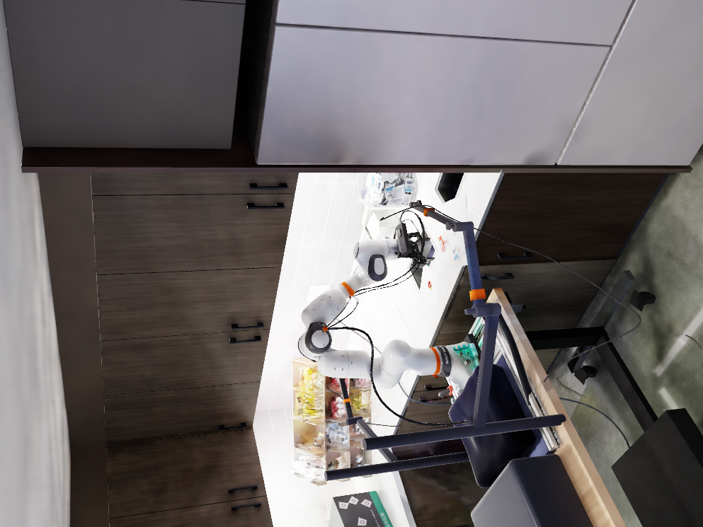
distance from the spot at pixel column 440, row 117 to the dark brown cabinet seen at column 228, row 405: 2.2 meters.
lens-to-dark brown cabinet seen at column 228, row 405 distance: 3.8 meters.
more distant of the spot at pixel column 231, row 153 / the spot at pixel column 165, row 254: The spot at pixel column 165, row 254.
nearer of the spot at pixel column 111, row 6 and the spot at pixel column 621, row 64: The spot at pixel column 111, row 6.
